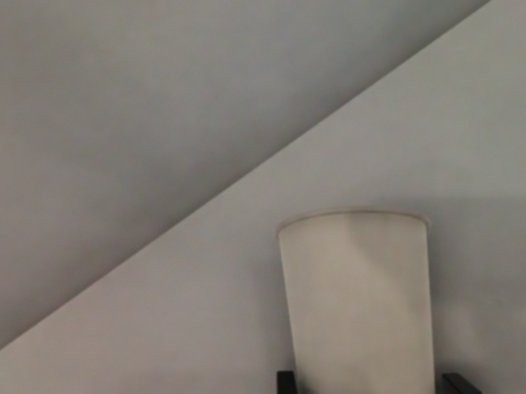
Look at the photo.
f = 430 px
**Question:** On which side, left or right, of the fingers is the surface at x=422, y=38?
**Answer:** right

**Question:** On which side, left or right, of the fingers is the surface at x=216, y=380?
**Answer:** left

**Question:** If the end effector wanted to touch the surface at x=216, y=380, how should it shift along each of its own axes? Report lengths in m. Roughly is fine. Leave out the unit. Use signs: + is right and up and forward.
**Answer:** [-0.07, -0.02, 0.05]

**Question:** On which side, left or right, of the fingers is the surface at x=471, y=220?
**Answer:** right

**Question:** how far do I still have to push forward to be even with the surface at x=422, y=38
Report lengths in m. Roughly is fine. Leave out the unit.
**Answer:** 0.12

